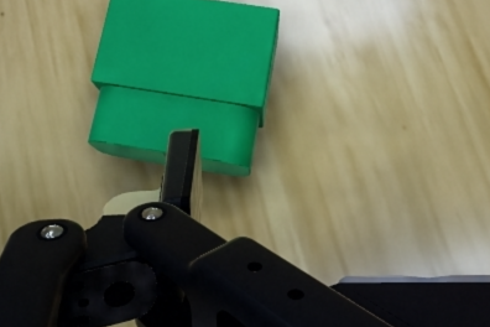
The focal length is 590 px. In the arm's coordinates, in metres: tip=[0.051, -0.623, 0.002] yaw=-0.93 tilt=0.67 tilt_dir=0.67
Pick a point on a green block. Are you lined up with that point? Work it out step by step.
Green block: at (213, 45)
Where the gripper would land if lowered vertically: (328, 175)
Offset right in the picture: about -0.042 m
Offset up in the picture: about 0.042 m
Picture right, in the arm's axes = (cos(yaw), sin(yaw)) = (cos(-0.93), sin(-0.93)) = (0.598, -0.802)
Picture up, in the arm's axes = (-sin(yaw), cos(yaw)) = (0.802, 0.598)
Move = offset right * picture right + offset up * picture up = -0.042 * (0.598, -0.802) + 0.042 * (0.802, 0.598) = (0.009, 0.059) m
Target = tip + move = (0.051, -0.623) + (0.009, 0.059) = (0.060, -0.564) m
Length of the move = sqrt(0.009^2 + 0.059^2) = 0.060 m
Lined up (within 0.02 m)? 0.060 >= 0.02, so no
